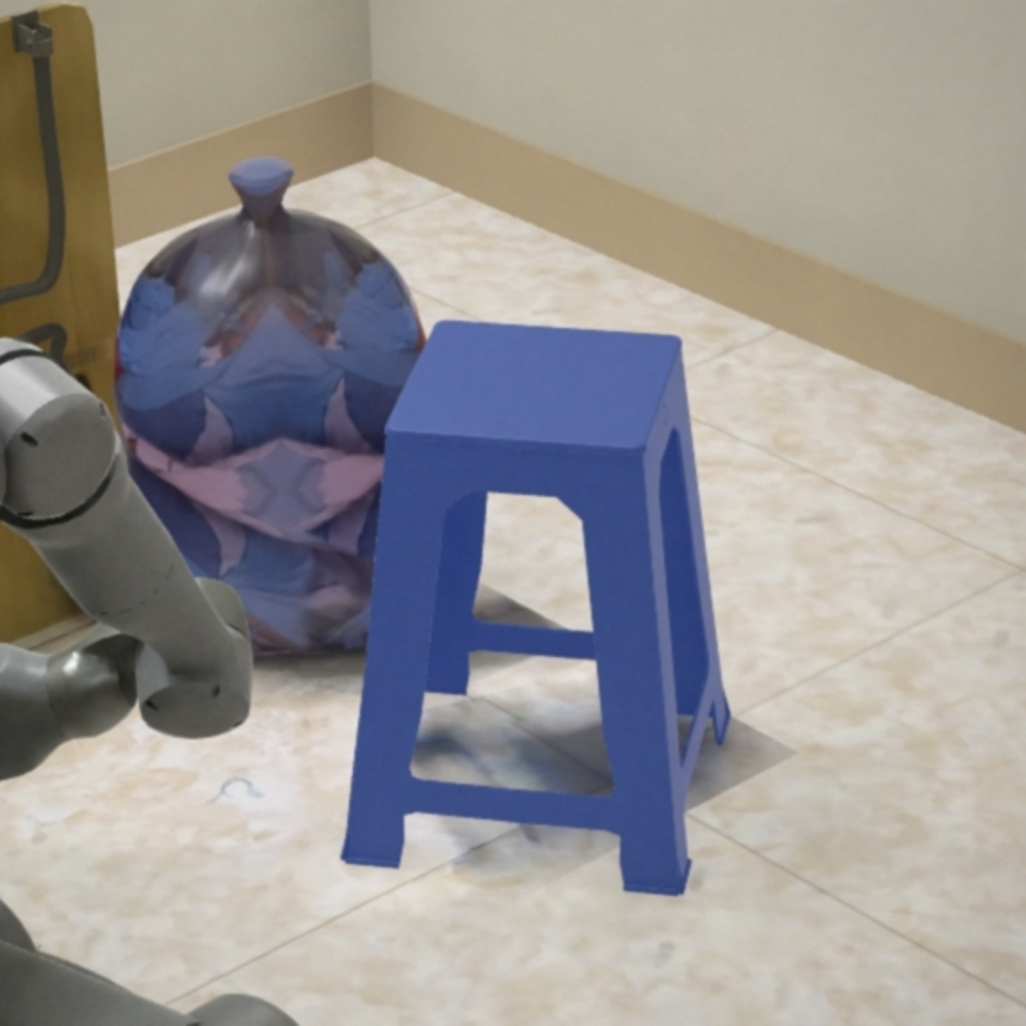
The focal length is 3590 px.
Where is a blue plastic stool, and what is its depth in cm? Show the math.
Location: (519, 412)
Edges: (531, 824), (582, 329)
Apparent size = √((582 − 531)² + (824 − 329)²) = 498 px
Real size ≈ 46.0 cm
Distance from the camera = focal length × real size / apparent size = 3590 × 46.0 / 498 = 331.6 cm
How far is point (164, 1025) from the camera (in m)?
2.323
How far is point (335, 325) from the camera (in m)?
3.545
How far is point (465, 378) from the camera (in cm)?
327.6
